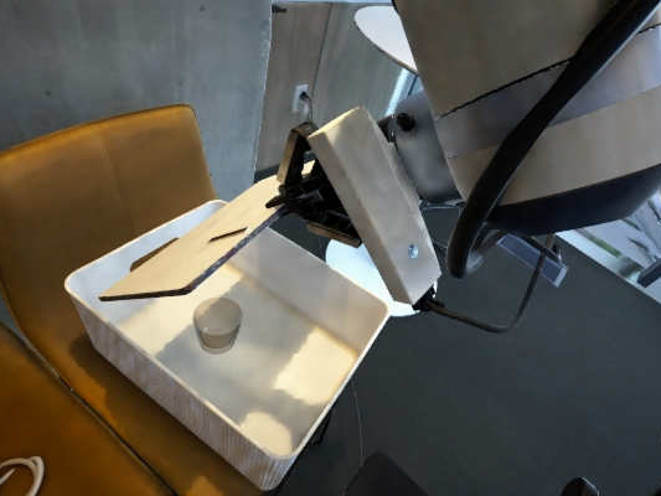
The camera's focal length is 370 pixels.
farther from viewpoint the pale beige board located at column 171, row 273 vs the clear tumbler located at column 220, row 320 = The clear tumbler
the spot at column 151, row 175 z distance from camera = 66.0cm
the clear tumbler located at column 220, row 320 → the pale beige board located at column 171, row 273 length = 32.5cm
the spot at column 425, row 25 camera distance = 15.2cm
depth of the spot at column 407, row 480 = 49.0cm
